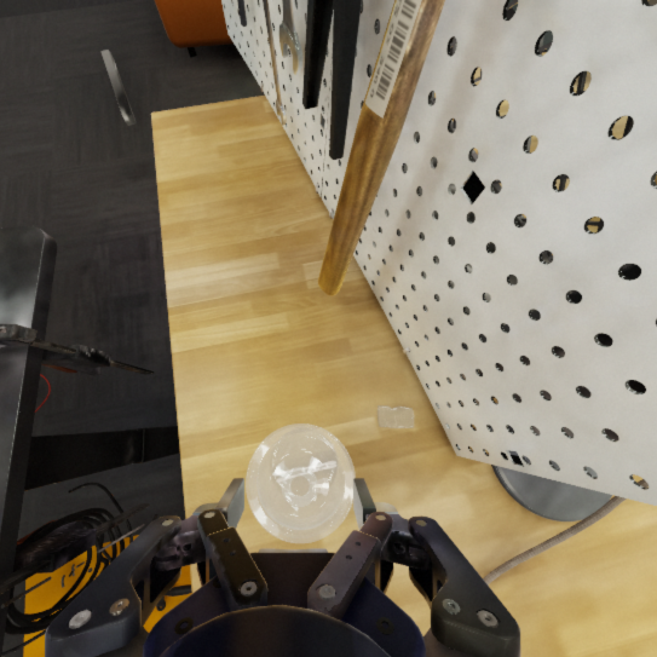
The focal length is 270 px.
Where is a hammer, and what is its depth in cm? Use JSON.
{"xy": [384, 117], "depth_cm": 15.0}
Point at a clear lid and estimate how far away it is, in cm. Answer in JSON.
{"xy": [283, 494], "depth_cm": 20.7}
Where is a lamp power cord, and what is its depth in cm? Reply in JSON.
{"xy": [569, 534], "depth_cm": 26.0}
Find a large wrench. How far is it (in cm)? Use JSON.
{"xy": [288, 19], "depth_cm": 26.6}
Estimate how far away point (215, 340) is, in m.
0.36
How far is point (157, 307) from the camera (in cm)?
116.8
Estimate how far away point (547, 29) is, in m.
0.11
